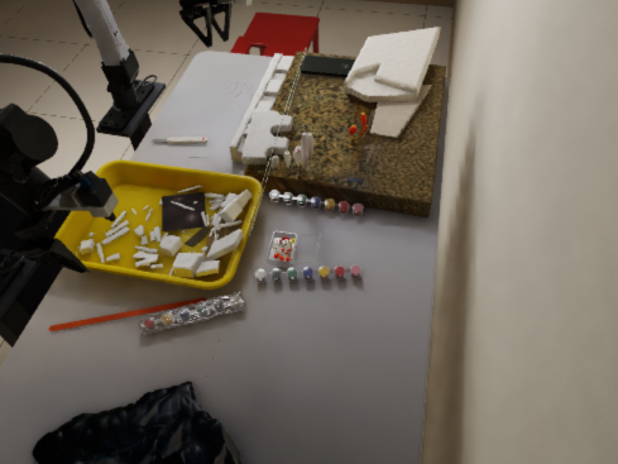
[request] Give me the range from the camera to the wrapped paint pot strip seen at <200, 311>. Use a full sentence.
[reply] Looking through the camera, the wrapped paint pot strip seen at <200, 311> is about 98.2 cm away.
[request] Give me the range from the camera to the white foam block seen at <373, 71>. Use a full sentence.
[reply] Looking through the camera, the white foam block seen at <373, 71> is about 135.7 cm away.
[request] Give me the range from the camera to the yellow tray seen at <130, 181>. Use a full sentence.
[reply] Looking through the camera, the yellow tray seen at <130, 181> is about 122.0 cm away.
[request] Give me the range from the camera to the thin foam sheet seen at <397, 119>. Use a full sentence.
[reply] Looking through the camera, the thin foam sheet seen at <397, 119> is about 126.4 cm away.
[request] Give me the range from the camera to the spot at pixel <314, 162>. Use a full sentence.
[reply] Looking through the camera, the spot at pixel <314, 162> is about 119.2 cm away.
